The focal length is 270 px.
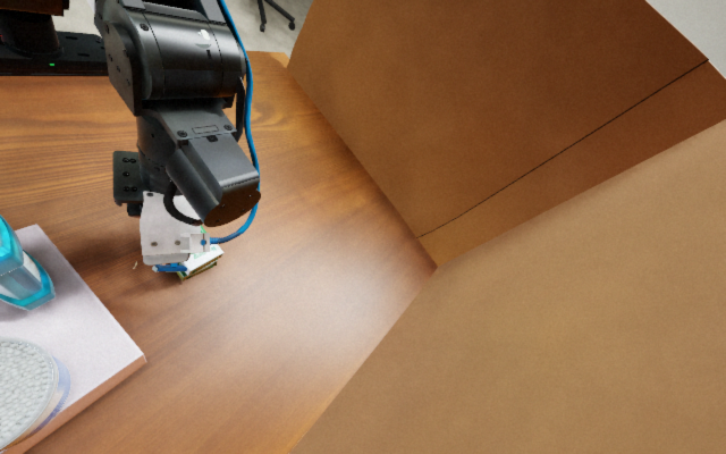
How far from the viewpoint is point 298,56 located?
797 millimetres

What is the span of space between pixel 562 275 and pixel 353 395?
13.68 inches

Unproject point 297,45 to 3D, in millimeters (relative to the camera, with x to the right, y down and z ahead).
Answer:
(-189, -523, 785)

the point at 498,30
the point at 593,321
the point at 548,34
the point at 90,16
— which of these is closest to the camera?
the point at 593,321

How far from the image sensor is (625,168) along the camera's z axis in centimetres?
47.2

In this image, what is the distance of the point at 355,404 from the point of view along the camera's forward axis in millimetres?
400

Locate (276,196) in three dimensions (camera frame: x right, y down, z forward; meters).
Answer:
(-0.192, -0.067, 0.601)

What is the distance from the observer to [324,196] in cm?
68.0

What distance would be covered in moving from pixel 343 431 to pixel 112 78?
0.438m

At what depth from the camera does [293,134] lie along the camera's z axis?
0.722 meters

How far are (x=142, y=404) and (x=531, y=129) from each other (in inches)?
30.14

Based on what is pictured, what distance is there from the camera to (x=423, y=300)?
0.620 m

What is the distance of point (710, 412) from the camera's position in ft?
0.448

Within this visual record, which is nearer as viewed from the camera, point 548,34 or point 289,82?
point 548,34

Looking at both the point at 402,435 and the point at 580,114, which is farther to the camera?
the point at 580,114

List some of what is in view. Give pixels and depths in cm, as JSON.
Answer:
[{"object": "round jar", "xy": [65, 377], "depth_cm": 23.8}]

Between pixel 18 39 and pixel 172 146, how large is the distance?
0.441 meters

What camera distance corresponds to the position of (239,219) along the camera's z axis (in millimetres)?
530
